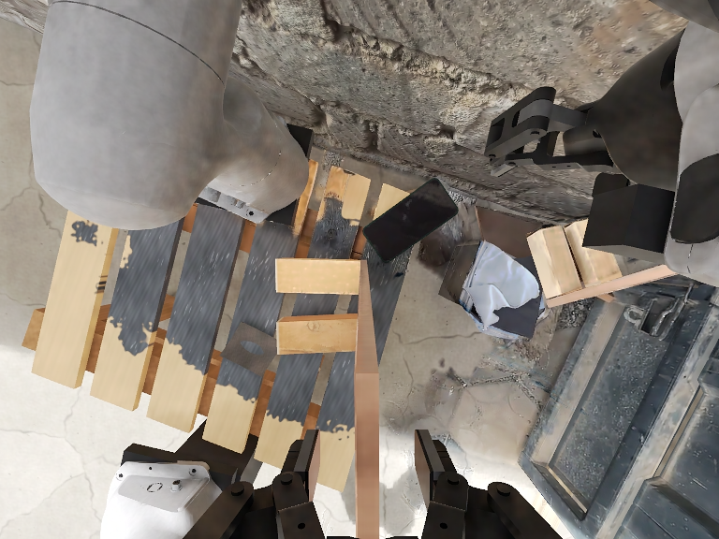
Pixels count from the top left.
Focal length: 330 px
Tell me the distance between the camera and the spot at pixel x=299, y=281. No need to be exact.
around 0.59m

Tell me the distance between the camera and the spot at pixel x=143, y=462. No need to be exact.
around 0.60m

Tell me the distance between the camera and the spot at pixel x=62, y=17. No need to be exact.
around 0.20m

